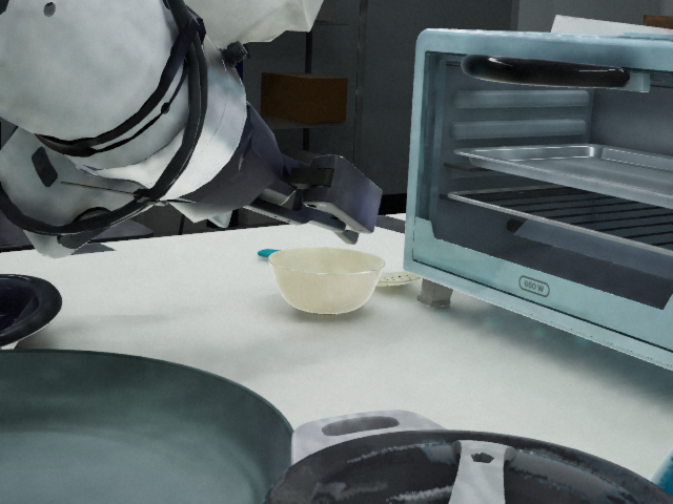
Which one is deeper in the image, the spot at <256, 119> or the small cream bowl at <343, 276>?
1: the small cream bowl at <343, 276>
2: the spot at <256, 119>

1

Which one is deeper in the image, the spot at <541, 337> or the spot at <391, 275>?
1: the spot at <541, 337>
2: the spot at <391, 275>

2

Which one is deeper in the image, the spot at <337, 484> or the spot at <6, 446>?
1: the spot at <337, 484>
2: the spot at <6, 446>

2

Which one is deeper in the image, the spot at <249, 146> or the spot at <54, 269>?
1: the spot at <249, 146>
2: the spot at <54, 269>

2

Please determine how far apart the small cream bowl at <343, 276> and the spot at <256, 119> are.
1: 28.1 cm
2: 18.5 cm

2

